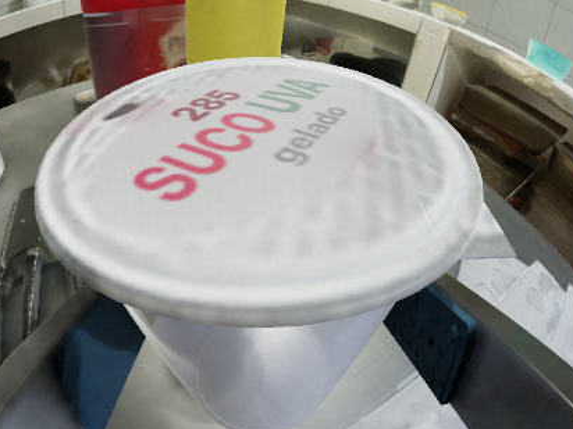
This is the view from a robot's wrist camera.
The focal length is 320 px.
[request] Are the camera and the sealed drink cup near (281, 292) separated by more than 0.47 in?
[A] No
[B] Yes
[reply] B
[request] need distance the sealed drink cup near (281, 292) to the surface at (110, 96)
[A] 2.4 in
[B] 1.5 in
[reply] A
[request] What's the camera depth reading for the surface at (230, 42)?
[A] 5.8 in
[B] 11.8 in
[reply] A
